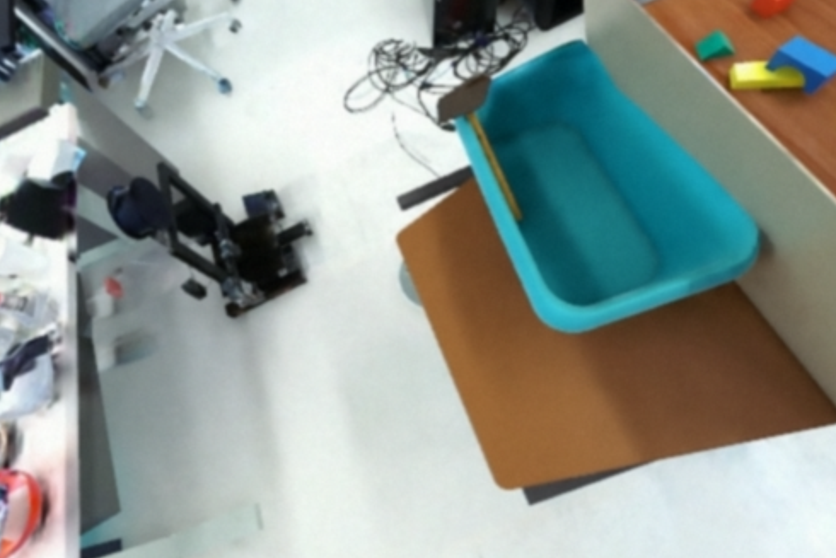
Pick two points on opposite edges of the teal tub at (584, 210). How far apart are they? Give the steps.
Actual span ≈ 24.6 cm
Edges: (498, 230), (673, 140)
Apparent span = sqrt((673 - 498)^2 + (230 - 140)^2) = 197 px
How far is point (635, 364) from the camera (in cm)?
57.4
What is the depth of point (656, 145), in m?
0.553
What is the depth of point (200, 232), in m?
1.491
